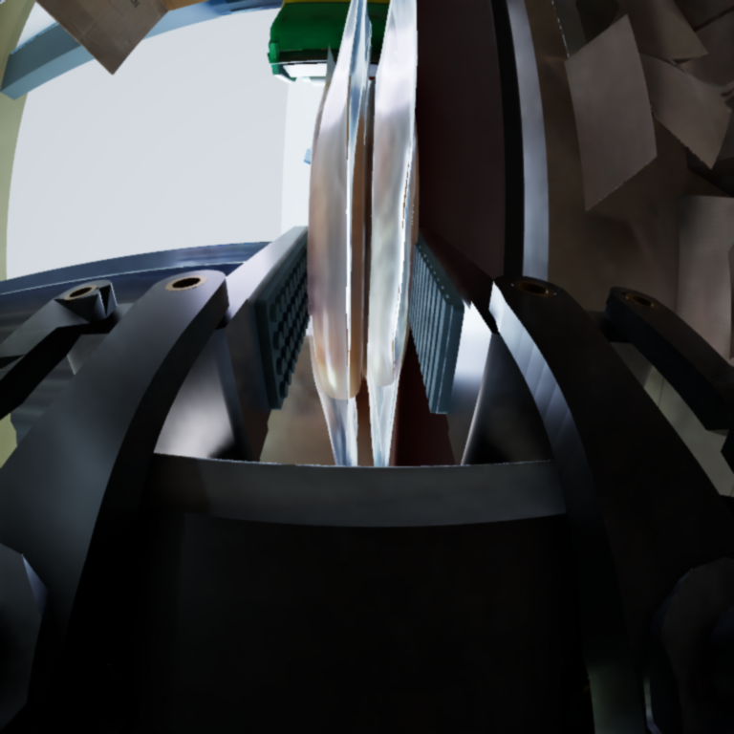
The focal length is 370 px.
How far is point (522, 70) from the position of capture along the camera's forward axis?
411 mm

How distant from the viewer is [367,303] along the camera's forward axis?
0.327 ft

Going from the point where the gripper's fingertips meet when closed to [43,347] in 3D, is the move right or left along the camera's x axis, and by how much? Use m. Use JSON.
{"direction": "left", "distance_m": 0.036}

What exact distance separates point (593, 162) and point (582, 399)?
37.5 cm

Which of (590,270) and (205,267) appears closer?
(590,270)

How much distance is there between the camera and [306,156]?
0.82 meters

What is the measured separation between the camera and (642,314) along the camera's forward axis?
0.04 m

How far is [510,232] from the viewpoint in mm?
166

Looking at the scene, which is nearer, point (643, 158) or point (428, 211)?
point (428, 211)

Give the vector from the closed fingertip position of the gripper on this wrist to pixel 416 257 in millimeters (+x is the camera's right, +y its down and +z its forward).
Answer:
(14, 4, -22)

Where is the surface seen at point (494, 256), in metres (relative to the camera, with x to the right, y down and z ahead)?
(0.052, -0.045, 0.139)

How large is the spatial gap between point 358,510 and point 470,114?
0.16m

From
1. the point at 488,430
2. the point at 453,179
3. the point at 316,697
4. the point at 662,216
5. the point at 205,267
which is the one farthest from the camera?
the point at 205,267

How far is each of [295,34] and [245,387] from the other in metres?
0.16

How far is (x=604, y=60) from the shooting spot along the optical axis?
224 millimetres

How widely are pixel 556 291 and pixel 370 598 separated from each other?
0.145ft

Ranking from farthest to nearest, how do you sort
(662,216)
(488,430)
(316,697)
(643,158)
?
(662,216), (643,158), (488,430), (316,697)

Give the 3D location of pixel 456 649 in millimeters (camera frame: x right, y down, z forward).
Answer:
(4, 14, 14)

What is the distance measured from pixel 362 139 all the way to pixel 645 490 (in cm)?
9.8

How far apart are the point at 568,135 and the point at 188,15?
4.070 ft

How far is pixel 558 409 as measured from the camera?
2.5 centimetres

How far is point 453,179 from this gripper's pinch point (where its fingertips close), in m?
0.06

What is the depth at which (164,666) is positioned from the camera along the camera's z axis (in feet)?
0.04

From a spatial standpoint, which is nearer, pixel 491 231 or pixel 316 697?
pixel 316 697

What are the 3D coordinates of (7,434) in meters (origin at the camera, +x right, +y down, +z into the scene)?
(-1.562, 0.292, 1.034)

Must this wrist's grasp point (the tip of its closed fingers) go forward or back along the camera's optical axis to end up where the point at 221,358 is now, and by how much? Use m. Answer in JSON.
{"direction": "back", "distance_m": 0.065}

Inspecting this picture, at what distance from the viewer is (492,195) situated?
13.2 centimetres
